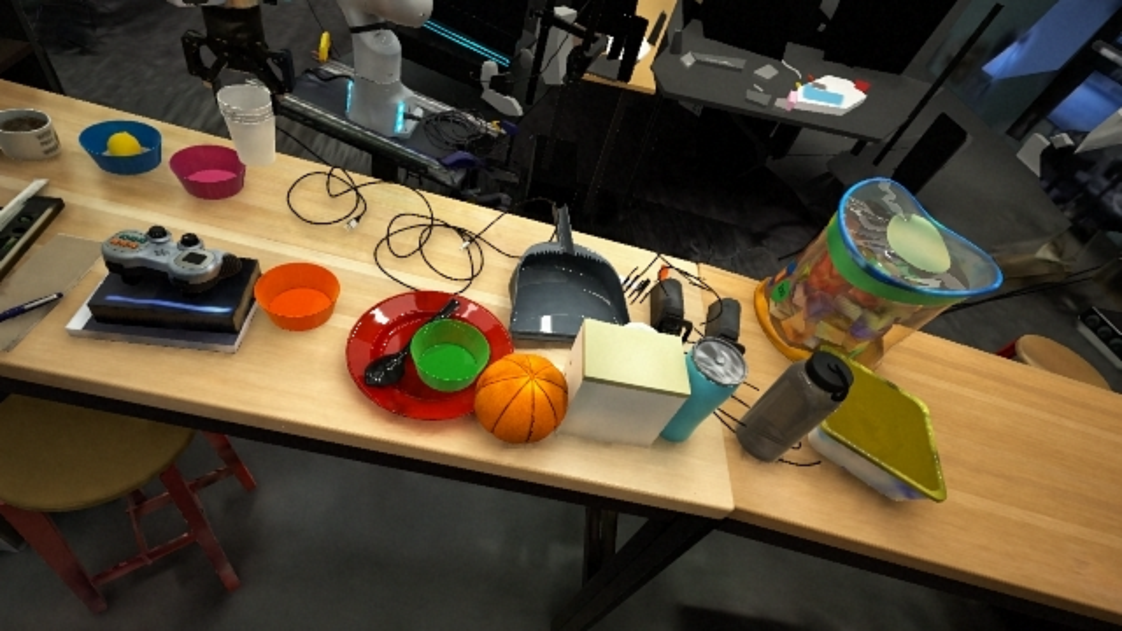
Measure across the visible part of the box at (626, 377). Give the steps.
Physical size ~ 18.7 cm
Opposite edges: (615, 443), (635, 327)
Size in pixels = sqrt((635 - 615)**2 + (443 - 327)**2) = 118 px
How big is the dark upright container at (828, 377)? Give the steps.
Physical size ~ 21.8 cm
Opposite edges: (747, 453), (842, 359)
Size in pixels = sqrt((842 - 747)**2 + (453 - 359)**2) = 134 px
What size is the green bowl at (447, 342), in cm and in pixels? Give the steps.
Physical size ~ 12.3 cm
Opposite edges: (415, 366), (487, 342)
Size in pixels = sqrt((487 - 415)**2 + (366 - 342)**2) = 76 px
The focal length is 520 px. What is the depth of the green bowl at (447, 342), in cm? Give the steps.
Distance from the camera = focal length * physical size / size in pixels = 520 * 12.3 / 76 = 84.2 cm
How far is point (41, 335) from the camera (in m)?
0.706
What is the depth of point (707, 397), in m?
0.749
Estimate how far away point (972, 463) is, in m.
1.002
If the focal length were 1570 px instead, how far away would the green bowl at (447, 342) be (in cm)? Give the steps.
Distance from the camera = focal length * physical size / size in pixels = 1570 * 12.3 / 76 = 254.1 cm
